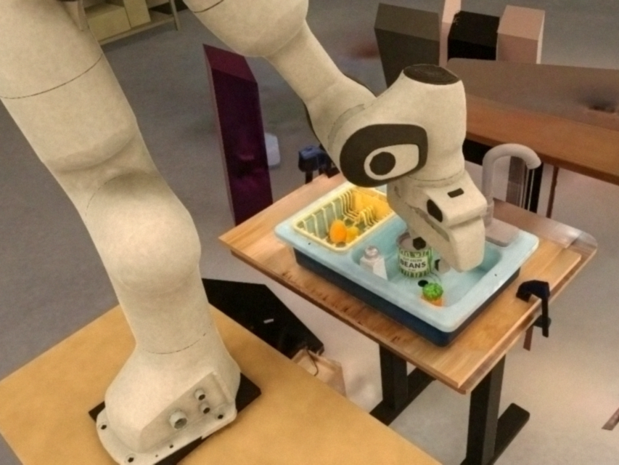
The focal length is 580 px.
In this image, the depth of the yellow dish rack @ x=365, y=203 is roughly 1123 mm.
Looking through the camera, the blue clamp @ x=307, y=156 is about 1292 mm away.
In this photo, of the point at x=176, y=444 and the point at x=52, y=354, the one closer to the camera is the point at x=176, y=444.
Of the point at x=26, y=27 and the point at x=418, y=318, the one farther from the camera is the point at x=418, y=318.
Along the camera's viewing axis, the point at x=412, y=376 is 1651 mm out.
